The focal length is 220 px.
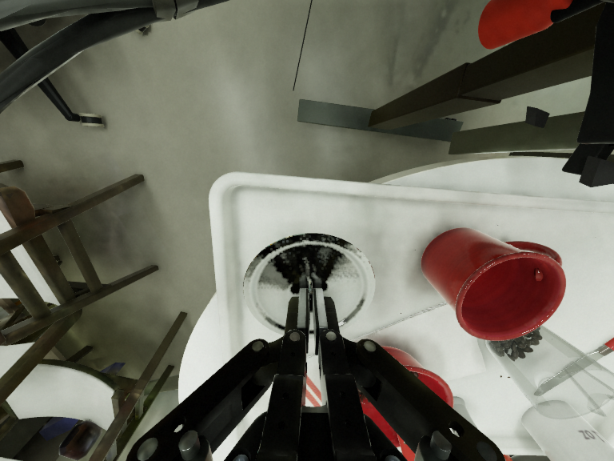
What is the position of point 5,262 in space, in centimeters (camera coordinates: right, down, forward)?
(-70.6, 7.4, 50.9)

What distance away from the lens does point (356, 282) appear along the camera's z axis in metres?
0.162

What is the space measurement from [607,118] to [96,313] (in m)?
1.793

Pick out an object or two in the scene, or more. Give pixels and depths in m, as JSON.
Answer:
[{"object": "office chair", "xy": [48, 91], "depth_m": 0.720}, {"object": "guest chair", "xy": [50, 379], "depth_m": 0.812}, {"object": "clear plastic measuring cup", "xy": [564, 390], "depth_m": 0.260}, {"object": "red mug", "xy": [512, 305], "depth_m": 0.219}]

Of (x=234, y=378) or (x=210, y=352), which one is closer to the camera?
(x=234, y=378)

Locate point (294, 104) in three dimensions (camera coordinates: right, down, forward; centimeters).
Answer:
(-4.8, -48.8, 84.2)

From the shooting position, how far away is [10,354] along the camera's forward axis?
2.019 ft

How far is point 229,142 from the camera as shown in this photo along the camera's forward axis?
0.890 metres

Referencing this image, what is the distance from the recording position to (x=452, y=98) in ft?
1.207

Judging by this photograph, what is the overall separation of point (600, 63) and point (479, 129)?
3.64 inches

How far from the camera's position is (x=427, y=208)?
0.789 ft

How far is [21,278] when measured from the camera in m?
0.544

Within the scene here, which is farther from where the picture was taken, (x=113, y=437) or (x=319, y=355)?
(x=113, y=437)

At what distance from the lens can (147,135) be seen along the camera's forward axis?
0.879 metres

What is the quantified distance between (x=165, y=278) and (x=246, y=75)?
3.332 feet

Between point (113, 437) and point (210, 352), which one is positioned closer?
point (210, 352)

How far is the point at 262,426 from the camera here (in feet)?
0.259

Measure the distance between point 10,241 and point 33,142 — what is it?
2.257 feet
